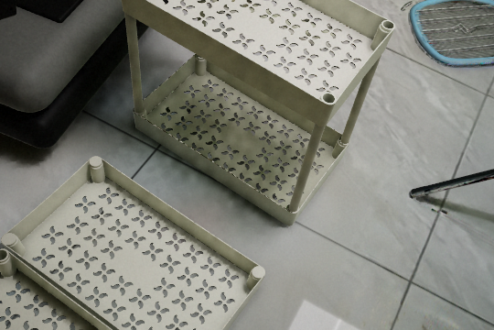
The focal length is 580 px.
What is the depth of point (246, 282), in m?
0.920
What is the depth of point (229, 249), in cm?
91.1
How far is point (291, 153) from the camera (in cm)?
107.8
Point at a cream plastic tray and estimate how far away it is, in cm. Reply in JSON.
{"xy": [30, 278], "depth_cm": 86.9}
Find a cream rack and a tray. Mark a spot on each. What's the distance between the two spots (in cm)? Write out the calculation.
Cream rack: at (283, 97), depth ≈ 77.1 cm
Tray: at (143, 266), depth ≈ 90.9 cm
Gap in the image plane ≈ 33.0 cm
Depth gap = 90.9 - 77.1 = 13.8 cm
Distance = √(gap in the image plane² + depth gap²) = √(33.0² + 13.8²) = 35.8 cm
